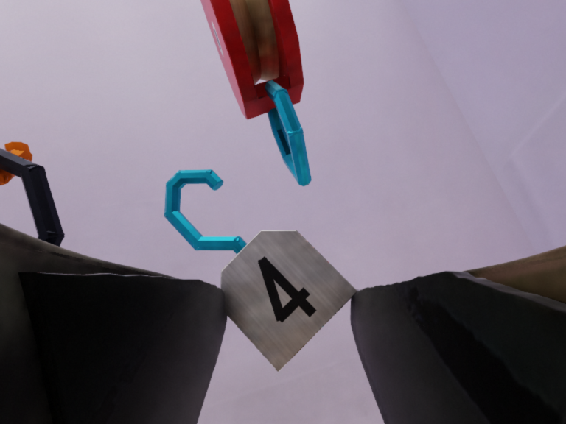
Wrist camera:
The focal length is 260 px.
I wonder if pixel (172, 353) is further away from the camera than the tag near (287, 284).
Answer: Nope.
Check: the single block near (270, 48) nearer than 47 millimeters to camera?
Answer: Nope.
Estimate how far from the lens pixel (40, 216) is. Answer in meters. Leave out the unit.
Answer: 0.076
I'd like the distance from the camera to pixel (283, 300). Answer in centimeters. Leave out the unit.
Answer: 7.8
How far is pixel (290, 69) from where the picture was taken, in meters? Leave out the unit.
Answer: 0.079
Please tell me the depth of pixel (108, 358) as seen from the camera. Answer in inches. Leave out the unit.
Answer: 1.1
